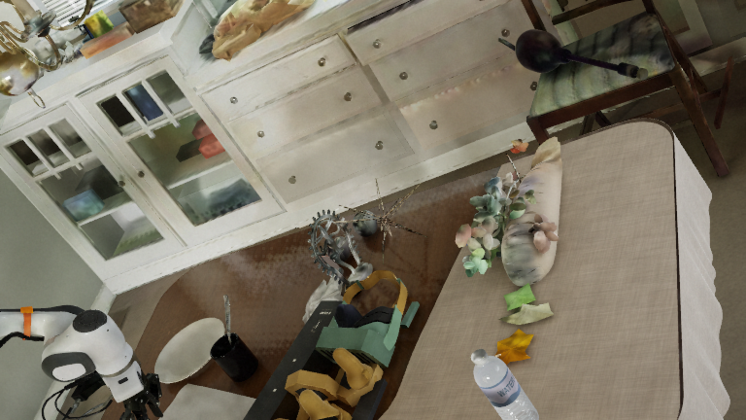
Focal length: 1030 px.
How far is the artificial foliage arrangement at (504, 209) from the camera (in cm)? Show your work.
Actual size ≈ 19.7 cm
Opposite edges: (475, 208), (559, 213)
Apparent size = √((559 − 475)² + (213 − 208)²) = 84 px
Depth = focal length × actual size ÷ apparent size = 1030 × 19.7 ÷ 84 = 241.6 cm
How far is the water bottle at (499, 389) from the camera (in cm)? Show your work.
Actual size ≈ 6.1 cm
Opposite edges: (487, 398), (515, 379)
Apparent size = √((515 − 487)² + (398 − 379)²) = 34 px
Depth = focal length × actual size ÷ apparent size = 1030 × 6.1 ÷ 34 = 184.8 cm
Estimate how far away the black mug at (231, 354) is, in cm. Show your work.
Actual size ≈ 12.3 cm
Opposite edges: (218, 339), (251, 376)
Apparent size = √((251 − 218)² + (376 − 339)²) = 50 px
Depth = focal length × actual size ÷ apparent size = 1030 × 12.3 ÷ 50 = 253.4 cm
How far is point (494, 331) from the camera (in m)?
2.148
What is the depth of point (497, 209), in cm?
232.2
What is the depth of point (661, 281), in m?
2.002
